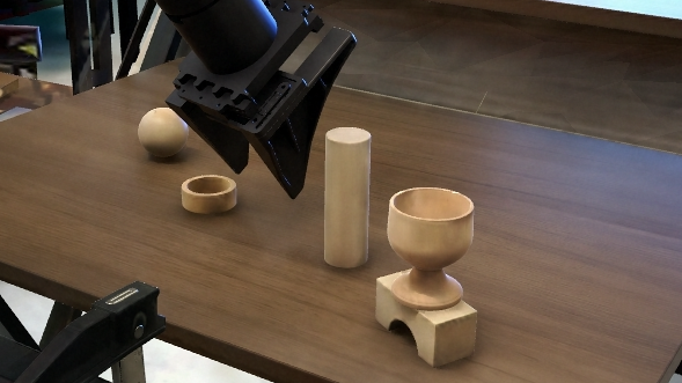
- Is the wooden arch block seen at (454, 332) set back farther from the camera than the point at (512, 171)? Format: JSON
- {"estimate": false}
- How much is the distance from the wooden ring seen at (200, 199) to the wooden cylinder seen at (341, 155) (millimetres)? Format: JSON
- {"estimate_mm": 148}
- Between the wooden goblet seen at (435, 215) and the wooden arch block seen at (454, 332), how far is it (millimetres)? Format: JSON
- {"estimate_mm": 68}
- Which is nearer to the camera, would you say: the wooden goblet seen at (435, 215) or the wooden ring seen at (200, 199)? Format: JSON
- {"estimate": "wooden goblet"}
